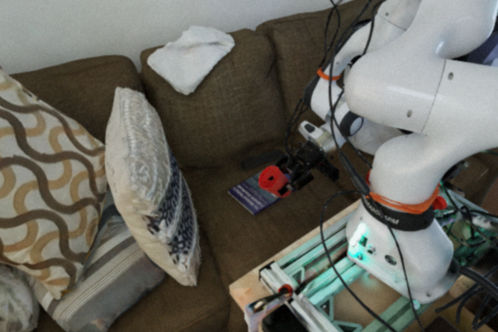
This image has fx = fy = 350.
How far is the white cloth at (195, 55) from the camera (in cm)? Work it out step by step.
Actual size: about 16.9 cm
Edge pixels: (178, 39), (211, 70)
Size in pixels = sqrt((211 - 178)^2 + (70 - 39)^2) = 45 px
Distance = focal length * actual size / size in pixels = 350 * 16.9 / 45 = 131.4 cm
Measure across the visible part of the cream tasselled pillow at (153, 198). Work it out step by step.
Actual size: about 54.7 cm
Edge pixels: (113, 104), (190, 285)
Size in pixels = sqrt((190 - 113)^2 + (285 - 104)^2) = 197 px
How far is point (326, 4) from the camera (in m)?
1.736
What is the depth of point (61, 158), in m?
0.841
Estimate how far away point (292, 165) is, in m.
1.029
